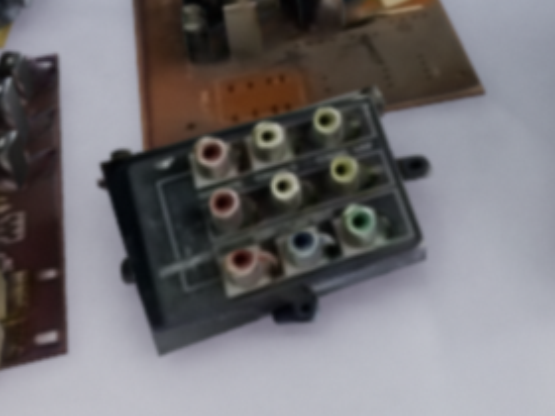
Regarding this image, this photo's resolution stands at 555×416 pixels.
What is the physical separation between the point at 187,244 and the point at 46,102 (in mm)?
104

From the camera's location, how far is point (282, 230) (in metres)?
0.232

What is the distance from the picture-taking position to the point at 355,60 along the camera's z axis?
30.7 cm

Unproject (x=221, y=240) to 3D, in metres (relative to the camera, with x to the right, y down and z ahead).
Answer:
(-0.014, 0.008, 0.233)

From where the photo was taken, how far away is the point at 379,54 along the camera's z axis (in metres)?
0.308

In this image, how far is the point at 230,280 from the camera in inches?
8.83

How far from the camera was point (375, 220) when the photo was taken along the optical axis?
0.223m

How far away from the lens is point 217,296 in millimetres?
228

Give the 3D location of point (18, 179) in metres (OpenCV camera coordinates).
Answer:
(-0.078, -0.009, 0.279)

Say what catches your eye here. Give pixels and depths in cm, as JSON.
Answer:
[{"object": "black rca jack block", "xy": [326, 214], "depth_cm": 23.3}]

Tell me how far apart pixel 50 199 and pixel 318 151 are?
0.287 feet

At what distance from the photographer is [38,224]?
269 millimetres

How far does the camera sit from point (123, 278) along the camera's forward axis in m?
0.247
